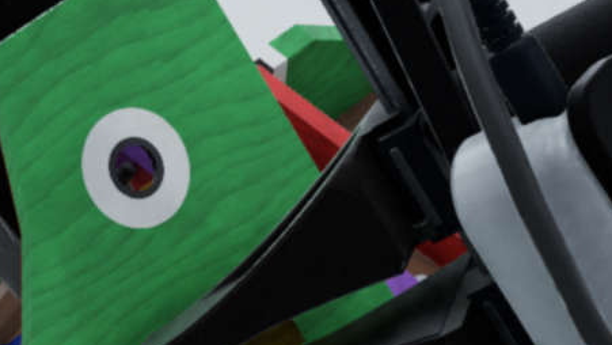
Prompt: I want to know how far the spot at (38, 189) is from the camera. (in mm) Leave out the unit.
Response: 562

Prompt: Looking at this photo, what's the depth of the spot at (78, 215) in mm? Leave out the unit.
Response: 566

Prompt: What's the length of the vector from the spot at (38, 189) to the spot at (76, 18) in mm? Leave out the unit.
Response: 38

